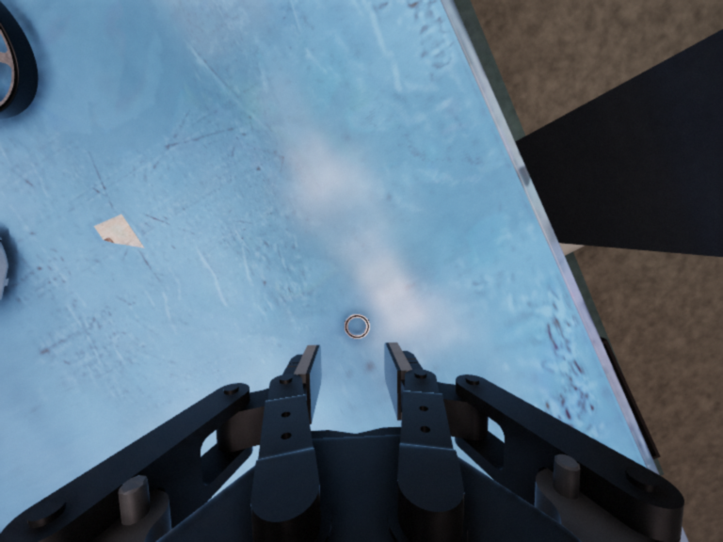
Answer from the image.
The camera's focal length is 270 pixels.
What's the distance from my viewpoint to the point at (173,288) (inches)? approx. 9 in
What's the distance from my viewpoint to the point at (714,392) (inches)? approx. 43 in
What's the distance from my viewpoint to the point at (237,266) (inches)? approx. 9 in
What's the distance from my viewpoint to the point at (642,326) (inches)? approx. 41 in
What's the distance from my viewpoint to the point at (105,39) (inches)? approx. 8 in
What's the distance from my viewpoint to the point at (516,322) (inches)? approx. 9 in
